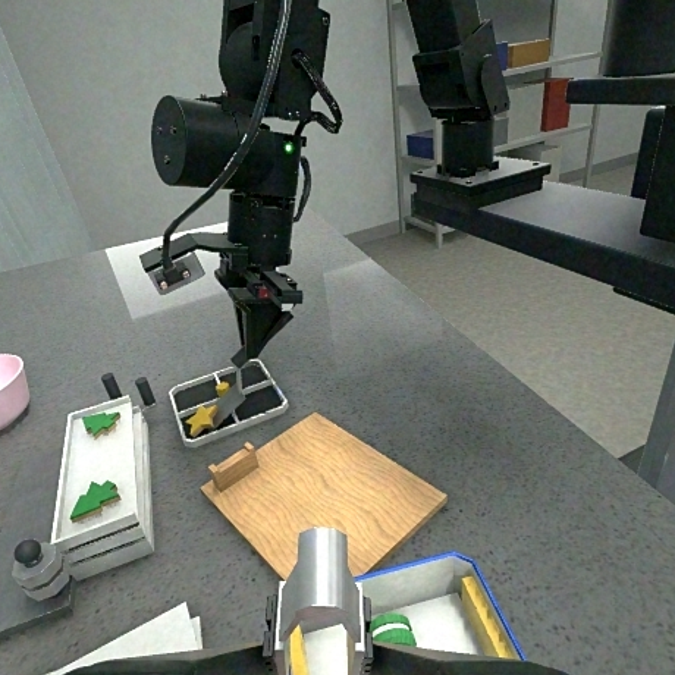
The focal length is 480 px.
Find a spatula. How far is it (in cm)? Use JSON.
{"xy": [235, 391], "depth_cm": 49.6}
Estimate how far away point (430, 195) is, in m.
0.608
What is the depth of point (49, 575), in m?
0.322
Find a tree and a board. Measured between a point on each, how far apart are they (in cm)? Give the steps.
Tree: at (104, 493), depth ≈ 36.8 cm
Board: at (253, 489), depth ≈ 40.3 cm
Offset in the image plane ≈ 10.9 cm
Depth offset = 40.3 − 36.8 = 3.5 cm
Straight-line distance = √(offset in the image plane² + depth offset²) = √(10.9² + 3.5²) = 11.4 cm
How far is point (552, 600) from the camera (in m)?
0.300
